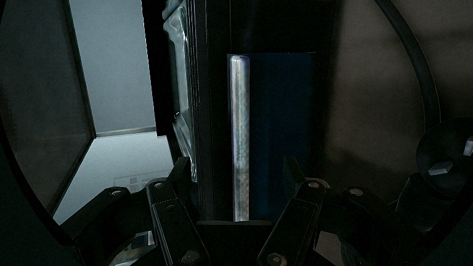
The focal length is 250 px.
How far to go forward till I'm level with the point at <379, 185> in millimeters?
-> 8 mm
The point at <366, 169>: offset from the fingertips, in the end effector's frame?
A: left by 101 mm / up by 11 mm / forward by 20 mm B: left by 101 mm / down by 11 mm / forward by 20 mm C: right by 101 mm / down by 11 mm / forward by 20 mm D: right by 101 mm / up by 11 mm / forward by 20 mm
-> C
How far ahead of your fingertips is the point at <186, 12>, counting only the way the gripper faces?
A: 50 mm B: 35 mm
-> A
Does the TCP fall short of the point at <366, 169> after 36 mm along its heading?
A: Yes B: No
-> B
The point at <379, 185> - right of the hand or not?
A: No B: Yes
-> B
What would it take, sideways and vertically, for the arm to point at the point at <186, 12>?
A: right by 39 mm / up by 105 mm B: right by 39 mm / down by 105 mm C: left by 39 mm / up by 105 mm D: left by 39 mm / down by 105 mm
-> C
